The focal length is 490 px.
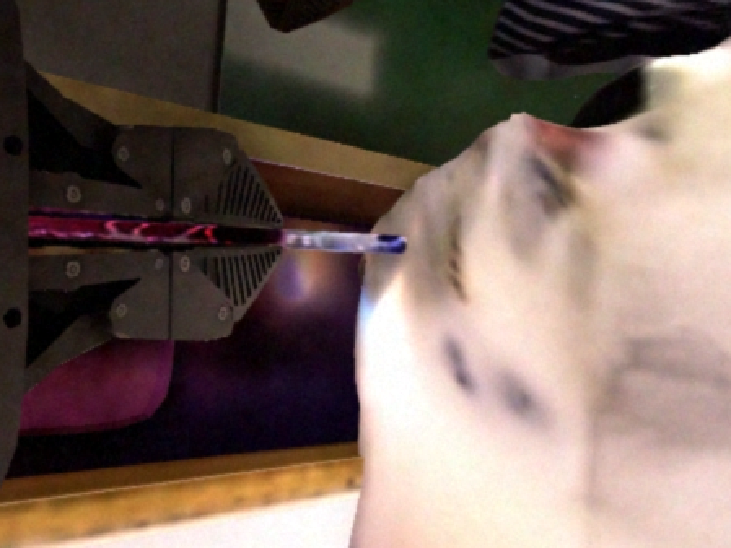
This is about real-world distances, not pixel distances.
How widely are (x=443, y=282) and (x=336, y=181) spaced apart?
3.24 inches

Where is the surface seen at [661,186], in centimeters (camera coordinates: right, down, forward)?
(13.9, -4.1, 20.7)

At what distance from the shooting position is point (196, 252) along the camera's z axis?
151 mm

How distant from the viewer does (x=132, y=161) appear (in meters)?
0.123

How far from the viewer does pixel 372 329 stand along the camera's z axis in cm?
19.7

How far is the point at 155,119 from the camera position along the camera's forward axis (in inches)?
8.23

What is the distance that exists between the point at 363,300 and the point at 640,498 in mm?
128

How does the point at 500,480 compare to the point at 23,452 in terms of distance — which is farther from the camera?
the point at 23,452

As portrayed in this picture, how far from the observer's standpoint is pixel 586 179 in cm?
21.3

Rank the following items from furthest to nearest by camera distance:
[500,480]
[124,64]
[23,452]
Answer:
1. [124,64]
2. [23,452]
3. [500,480]

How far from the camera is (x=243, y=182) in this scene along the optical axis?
178 mm

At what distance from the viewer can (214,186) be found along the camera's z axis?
6.22 inches

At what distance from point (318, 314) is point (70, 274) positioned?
0.726 feet

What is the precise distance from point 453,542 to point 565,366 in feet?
0.261

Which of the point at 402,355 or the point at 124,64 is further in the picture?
the point at 124,64

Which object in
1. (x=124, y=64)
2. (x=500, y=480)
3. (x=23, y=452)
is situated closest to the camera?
(x=500, y=480)

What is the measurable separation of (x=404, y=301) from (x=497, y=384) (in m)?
0.051

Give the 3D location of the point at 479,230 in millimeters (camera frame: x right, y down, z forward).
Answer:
(54, -20, 220)

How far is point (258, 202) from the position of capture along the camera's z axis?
190mm

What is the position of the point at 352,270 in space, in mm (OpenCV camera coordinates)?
(-6, -2, 335)

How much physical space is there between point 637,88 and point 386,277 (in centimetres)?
25.2

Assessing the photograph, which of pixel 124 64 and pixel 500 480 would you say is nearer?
pixel 500 480

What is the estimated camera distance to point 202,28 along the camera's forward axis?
1.959 feet
